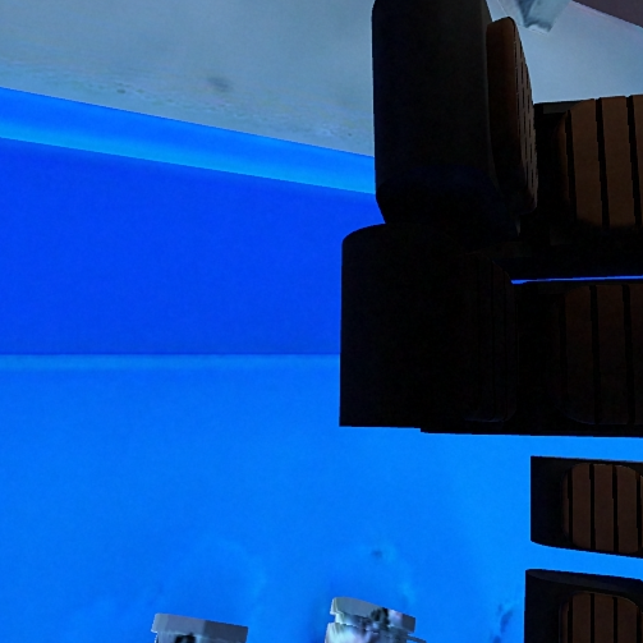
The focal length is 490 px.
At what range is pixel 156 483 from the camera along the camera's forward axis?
0.135 metres

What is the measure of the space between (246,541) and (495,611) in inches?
3.31

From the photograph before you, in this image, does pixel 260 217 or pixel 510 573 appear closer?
pixel 260 217

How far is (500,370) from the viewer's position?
0.172ft

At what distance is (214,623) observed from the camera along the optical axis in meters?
0.109

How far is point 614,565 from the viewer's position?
0.569 ft

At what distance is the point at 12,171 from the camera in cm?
9.7

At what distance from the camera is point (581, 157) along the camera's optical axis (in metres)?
0.065

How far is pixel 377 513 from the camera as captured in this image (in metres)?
0.153

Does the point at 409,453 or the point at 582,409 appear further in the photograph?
the point at 409,453

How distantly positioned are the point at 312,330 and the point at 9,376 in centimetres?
9.0

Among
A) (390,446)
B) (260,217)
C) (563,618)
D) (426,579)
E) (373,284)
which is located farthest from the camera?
(390,446)

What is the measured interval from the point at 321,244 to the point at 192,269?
34 mm

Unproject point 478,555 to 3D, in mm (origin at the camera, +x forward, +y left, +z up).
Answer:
(157, -53, -79)

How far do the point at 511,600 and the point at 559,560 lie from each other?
2.7 cm

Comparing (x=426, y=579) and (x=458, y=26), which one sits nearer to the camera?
(x=458, y=26)

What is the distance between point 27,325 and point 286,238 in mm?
74

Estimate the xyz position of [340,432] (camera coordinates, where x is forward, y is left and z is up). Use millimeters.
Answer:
(164, -7, -39)

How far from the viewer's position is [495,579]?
15.4 cm

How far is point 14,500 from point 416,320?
123 millimetres

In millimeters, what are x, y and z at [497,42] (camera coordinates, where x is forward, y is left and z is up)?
(50, -17, 26)

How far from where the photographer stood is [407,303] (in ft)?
0.151

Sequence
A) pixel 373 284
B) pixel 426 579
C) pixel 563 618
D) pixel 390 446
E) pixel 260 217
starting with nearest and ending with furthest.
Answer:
pixel 373 284 → pixel 563 618 → pixel 260 217 → pixel 426 579 → pixel 390 446
